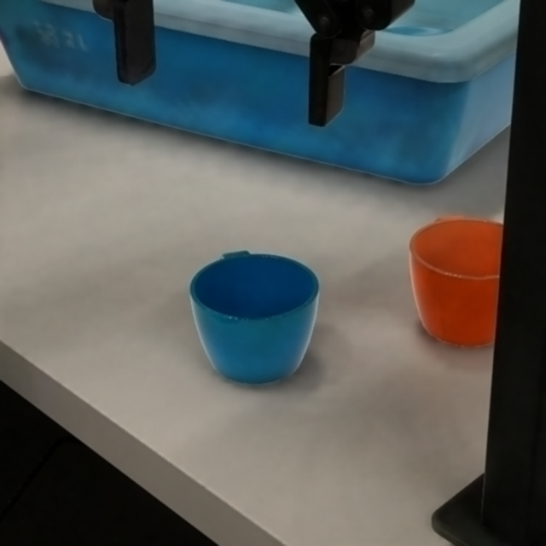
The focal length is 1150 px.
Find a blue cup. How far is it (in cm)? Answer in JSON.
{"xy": [238, 326], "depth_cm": 50.0}
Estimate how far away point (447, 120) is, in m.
0.662
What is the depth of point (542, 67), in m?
0.346
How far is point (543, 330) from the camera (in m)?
0.383
